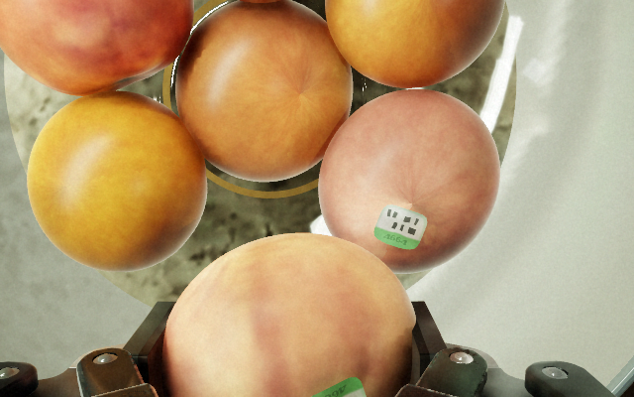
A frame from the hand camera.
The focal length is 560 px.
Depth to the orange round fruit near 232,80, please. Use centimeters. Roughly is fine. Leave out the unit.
18
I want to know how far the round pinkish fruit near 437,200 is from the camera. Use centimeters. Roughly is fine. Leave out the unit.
18
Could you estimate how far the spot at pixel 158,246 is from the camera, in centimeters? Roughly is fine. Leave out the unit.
19
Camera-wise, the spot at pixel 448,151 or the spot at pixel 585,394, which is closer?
spot at pixel 585,394
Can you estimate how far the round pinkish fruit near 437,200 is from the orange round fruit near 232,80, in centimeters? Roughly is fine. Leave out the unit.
8
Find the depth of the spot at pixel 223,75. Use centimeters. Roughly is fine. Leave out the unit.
18
